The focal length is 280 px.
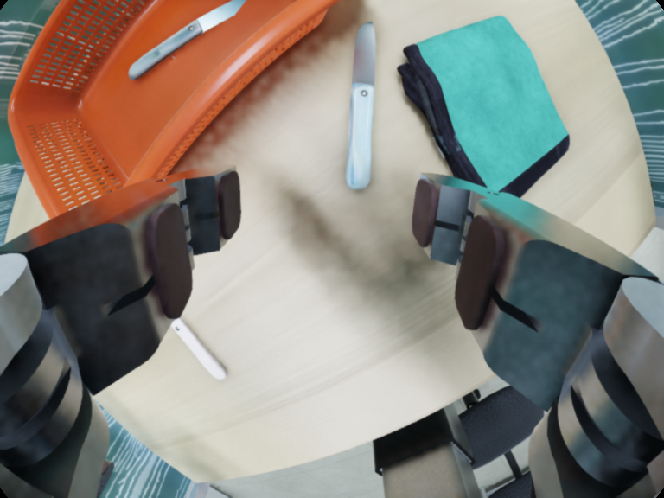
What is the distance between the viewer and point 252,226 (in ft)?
0.907

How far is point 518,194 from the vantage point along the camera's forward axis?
0.233 m

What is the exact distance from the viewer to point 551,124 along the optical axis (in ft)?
0.687

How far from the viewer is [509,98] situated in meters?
0.198

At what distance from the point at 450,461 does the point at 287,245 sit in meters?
0.375

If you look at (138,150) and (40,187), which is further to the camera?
(138,150)

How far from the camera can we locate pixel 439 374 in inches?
12.77

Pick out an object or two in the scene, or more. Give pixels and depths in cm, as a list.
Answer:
- light blue handled knife (360, 181): 24.9 cm
- green cloth (461, 92): 19.5 cm
- red plastic basket (175, 89): 23.1 cm
- pale handled knife (213, 367): 32.0 cm
- grey handled knife (162, 50): 20.9 cm

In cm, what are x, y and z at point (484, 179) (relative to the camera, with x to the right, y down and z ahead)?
(13.9, -6.3, 22.6)

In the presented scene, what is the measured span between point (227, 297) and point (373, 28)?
1.058 ft

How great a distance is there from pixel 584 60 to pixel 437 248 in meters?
0.375

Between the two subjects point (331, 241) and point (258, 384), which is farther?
point (258, 384)

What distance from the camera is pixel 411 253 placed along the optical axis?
0.278 m

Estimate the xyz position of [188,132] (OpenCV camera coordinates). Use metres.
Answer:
(-0.093, -0.076, 0.157)

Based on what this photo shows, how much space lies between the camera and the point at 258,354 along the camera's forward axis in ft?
1.060

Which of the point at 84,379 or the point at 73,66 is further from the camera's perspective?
the point at 73,66

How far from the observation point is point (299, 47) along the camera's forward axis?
22.3cm

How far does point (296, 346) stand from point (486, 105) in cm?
32.1
